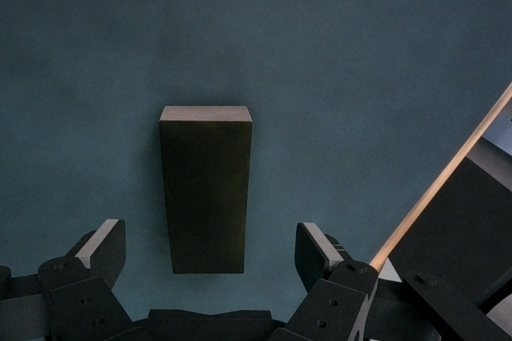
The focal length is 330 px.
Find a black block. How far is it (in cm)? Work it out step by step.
Location: (199, 159)
Opposite edges: (164, 190), (248, 190)
Span in the image = 248 - 164 = 84 px
Real span ≈ 4.7 cm
Depth = focal length * real span / span in the image = 330 * 4.7 / 84 = 18.5 cm
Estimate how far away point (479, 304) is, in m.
0.280
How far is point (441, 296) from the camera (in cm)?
9.0
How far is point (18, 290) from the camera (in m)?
0.096
